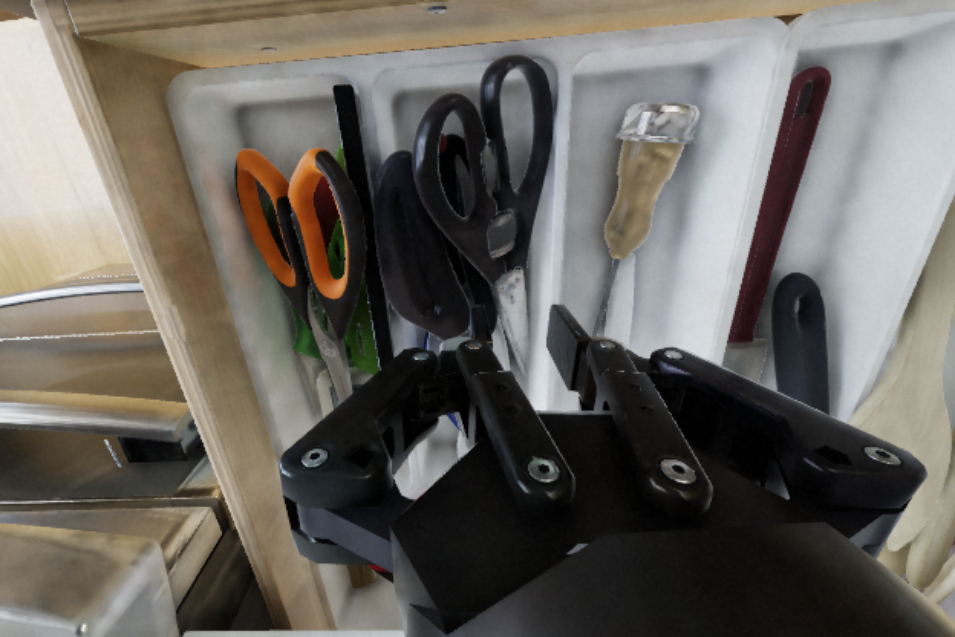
the dark handled turner @ x=795, y=328 lateral offset from jaws (cm) = 18.3 to the right
measured depth of the dark handled turner @ x=795, y=328 (cm) = 23.3
offset from gripper axis to the ice pick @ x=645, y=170 (cm) = 7.3 to the right and 6.4 up
end effector tip to the black handled scissors @ x=470, y=241 distance (cm) = 5.1
pixel x=127, y=8 lateral offset from the fingertips (cm) = 14.9 to the left
offset to pixel x=746, y=81, gripper frame (cm) = 11.3 to the right, 10.4 up and 5.6 forward
